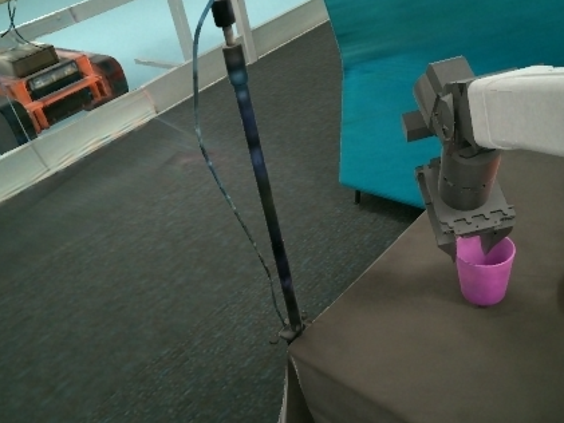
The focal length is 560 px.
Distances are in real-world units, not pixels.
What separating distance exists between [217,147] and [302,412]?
1867 millimetres

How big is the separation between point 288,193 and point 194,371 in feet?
2.800

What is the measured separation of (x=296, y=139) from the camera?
8.169 feet

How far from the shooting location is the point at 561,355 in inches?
26.61

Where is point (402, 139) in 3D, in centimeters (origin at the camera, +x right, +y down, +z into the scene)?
(37.0, -22.0, 171.9)

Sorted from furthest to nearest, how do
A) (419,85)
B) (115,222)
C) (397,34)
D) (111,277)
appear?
(115,222), (111,277), (397,34), (419,85)

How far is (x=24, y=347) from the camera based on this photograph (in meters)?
1.697

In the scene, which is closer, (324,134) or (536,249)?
(536,249)

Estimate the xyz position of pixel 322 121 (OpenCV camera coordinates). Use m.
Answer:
(0.187, -0.420, 2.597)

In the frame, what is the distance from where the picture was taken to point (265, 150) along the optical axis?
2.460 m

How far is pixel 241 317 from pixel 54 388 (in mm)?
550

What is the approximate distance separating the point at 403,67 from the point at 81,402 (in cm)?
129.4

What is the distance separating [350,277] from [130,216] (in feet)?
3.223

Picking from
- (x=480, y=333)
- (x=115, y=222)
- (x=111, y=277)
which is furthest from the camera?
(x=115, y=222)

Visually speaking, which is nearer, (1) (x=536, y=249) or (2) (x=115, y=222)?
(1) (x=536, y=249)

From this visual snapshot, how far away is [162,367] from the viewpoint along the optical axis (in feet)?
5.015

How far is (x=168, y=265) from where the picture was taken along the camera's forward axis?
6.242ft

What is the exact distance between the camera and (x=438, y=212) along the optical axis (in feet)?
2.055

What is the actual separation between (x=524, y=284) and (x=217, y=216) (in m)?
1.443

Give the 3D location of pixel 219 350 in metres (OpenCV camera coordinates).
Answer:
(-0.174, 0.384, 1.543)

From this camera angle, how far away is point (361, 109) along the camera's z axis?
178.8 centimetres

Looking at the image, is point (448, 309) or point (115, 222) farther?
point (115, 222)

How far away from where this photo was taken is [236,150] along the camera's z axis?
98.92 inches
